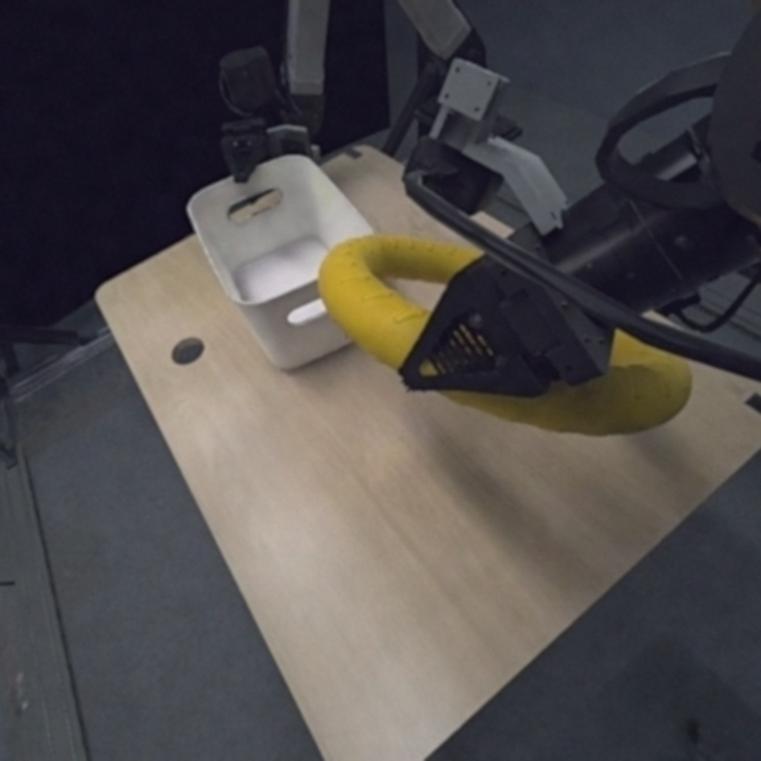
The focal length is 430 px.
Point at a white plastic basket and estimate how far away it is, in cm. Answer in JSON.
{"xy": [276, 242], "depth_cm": 72.1}
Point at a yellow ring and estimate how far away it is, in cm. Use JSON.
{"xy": [404, 258], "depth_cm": 40.9}
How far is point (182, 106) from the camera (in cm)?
154.7
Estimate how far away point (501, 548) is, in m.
0.43
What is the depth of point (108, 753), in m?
0.90
